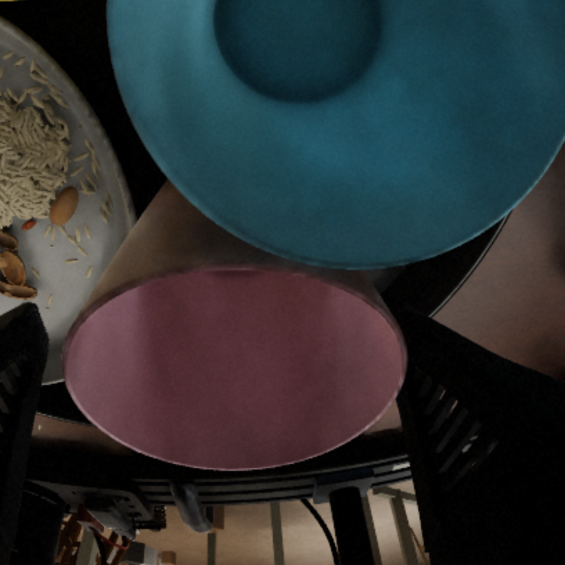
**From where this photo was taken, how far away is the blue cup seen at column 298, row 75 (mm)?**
117mm

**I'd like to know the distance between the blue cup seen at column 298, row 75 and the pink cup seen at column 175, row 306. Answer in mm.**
90mm

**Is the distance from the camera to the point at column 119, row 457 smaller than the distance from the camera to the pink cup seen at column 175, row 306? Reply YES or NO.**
NO

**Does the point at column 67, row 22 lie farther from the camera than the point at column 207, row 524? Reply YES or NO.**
NO

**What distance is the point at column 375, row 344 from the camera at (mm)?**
99mm

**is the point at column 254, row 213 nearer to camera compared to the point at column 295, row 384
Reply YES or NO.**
YES

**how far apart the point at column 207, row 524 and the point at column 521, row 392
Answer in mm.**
297mm

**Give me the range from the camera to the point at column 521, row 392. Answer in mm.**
58mm

